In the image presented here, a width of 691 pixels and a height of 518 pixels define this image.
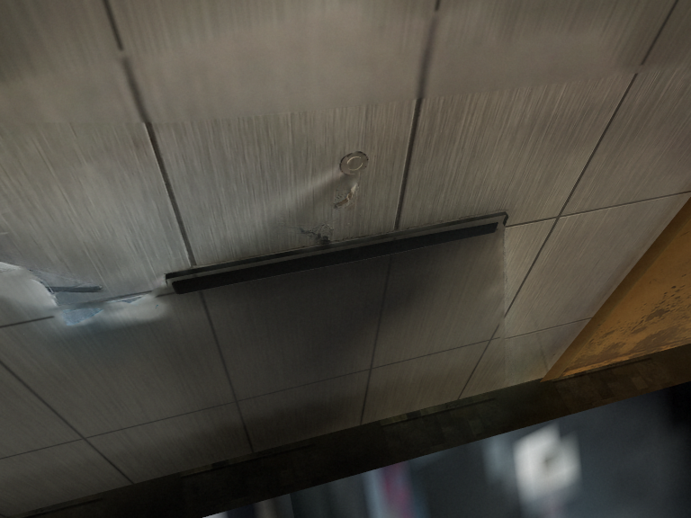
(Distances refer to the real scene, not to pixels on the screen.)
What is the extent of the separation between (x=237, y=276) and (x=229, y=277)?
0.013 m

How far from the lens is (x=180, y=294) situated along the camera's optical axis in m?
0.783

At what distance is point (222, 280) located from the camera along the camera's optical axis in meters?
0.783

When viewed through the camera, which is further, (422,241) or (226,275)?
(422,241)

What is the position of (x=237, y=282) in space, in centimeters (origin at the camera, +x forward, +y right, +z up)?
(79.8, -17.9, -3.9)

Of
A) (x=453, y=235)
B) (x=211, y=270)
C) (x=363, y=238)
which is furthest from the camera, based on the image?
(x=453, y=235)

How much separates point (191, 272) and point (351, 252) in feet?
0.853

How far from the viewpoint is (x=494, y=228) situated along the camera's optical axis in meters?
0.882

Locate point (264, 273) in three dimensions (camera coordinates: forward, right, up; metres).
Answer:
(0.799, -0.135, -0.025)

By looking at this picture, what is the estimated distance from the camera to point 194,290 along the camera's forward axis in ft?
2.568

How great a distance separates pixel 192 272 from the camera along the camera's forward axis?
0.743m

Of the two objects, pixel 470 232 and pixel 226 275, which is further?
pixel 470 232

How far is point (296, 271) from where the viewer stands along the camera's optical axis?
81.6cm

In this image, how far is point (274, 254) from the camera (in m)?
0.772

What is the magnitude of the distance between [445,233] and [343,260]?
0.617 feet

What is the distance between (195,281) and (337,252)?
233mm

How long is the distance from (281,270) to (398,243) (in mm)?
205

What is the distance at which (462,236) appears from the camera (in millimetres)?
873

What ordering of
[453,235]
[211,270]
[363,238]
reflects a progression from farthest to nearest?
[453,235] > [363,238] > [211,270]

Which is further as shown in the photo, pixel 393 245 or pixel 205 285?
pixel 393 245

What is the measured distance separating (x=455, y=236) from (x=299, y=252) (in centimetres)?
28.8

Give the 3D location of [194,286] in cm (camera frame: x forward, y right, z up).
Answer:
(77.6, -24.2, -4.4)

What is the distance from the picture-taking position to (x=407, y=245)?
33.33 inches
